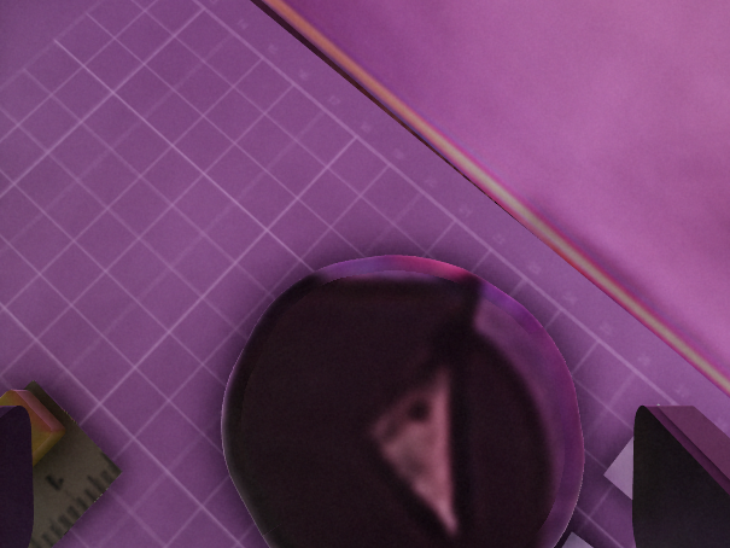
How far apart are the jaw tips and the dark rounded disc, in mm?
26 millimeters.

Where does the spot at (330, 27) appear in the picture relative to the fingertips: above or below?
Above.

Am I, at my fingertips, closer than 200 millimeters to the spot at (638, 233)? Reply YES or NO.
YES.

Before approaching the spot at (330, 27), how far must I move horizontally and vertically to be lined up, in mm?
5 millimeters to the left and 71 millimeters up.

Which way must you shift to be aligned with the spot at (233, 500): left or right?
Left.

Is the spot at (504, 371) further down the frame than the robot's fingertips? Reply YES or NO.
NO.

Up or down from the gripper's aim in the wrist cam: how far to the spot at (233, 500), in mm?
26 millimeters down.

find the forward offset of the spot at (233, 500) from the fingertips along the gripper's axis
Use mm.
40 millimeters.

